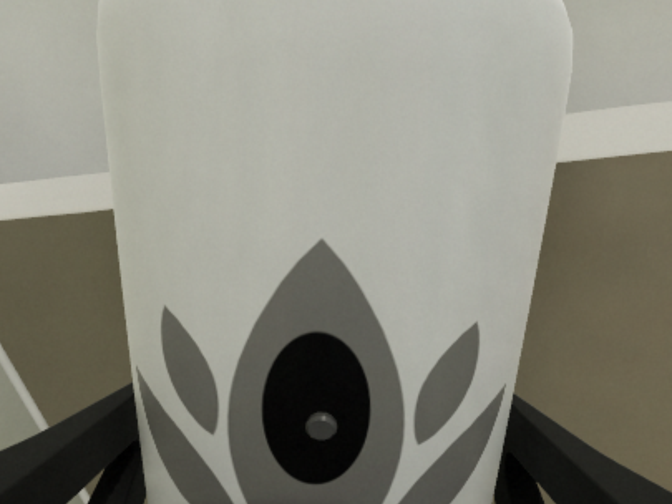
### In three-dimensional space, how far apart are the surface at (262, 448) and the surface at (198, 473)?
approx. 0.013 meters

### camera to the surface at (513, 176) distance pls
approx. 0.062 meters

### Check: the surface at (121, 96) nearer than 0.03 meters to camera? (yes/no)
no

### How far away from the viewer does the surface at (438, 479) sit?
approx. 0.070 meters

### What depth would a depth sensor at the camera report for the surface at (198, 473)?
approx. 0.071 meters

